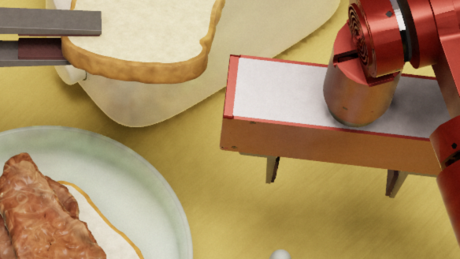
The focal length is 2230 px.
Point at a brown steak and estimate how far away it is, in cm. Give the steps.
Pixel: (72, 249)
Edges: (11, 243), (87, 225)
Size in the image = √((87 − 11)² + (243 − 225)²) = 78 px
Actual size ≈ 5.5 cm
Depth = focal length × actual size ÷ size in the image = 2230 × 5.5 ÷ 78 = 157.2 cm
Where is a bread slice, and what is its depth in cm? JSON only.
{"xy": [146, 31], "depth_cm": 147.2}
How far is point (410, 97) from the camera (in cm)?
140.4
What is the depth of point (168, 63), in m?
1.448
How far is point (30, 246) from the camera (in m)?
1.578
